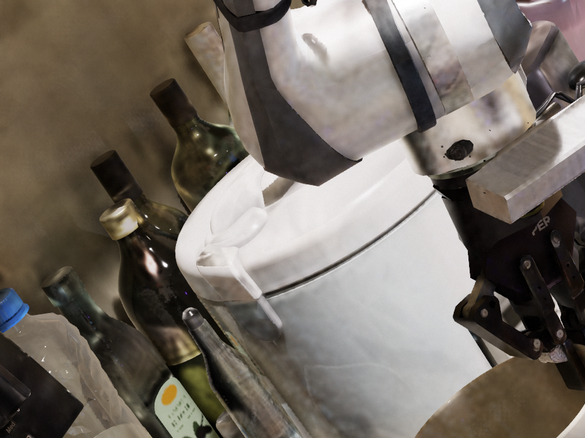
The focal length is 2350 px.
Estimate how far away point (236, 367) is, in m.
1.815
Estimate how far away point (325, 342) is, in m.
1.778
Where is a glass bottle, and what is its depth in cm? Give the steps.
Position in the image: (244, 385)
Endpoints: (221, 403), (261, 376)
Apparent span = √((261 - 221)² + (403 - 376)²) = 48 px
True span ≈ 3.8 cm
Depth = focal length × true span / apparent span = 2350 × 3.8 / 48 = 186.0 cm
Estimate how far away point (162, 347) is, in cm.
201.8
